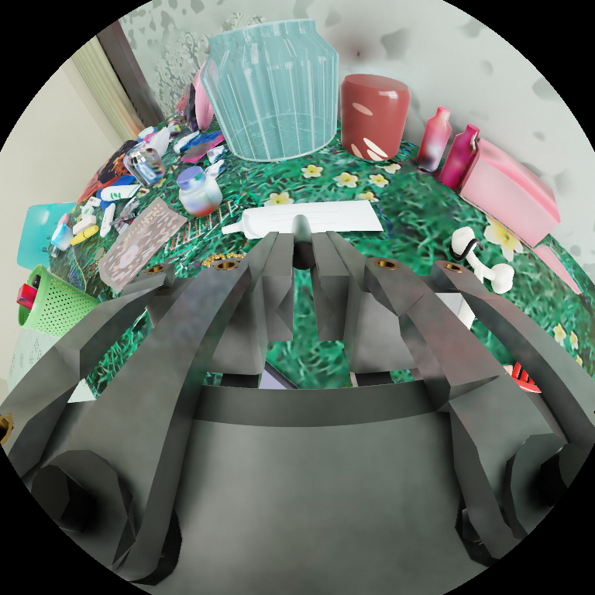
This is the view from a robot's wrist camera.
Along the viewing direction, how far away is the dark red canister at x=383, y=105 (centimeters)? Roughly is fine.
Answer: Looks like 19 centimeters.
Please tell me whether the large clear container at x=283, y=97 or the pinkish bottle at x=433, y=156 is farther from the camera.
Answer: The pinkish bottle sits farther back.
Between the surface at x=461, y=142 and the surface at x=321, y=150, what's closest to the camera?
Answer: Should be the surface at x=461, y=142.
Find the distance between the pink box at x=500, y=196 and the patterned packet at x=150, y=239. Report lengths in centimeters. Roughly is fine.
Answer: It's about 48 centimeters.
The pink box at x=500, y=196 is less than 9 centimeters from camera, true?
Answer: No
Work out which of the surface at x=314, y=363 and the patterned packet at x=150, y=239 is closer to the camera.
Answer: The surface at x=314, y=363, by the look of it.
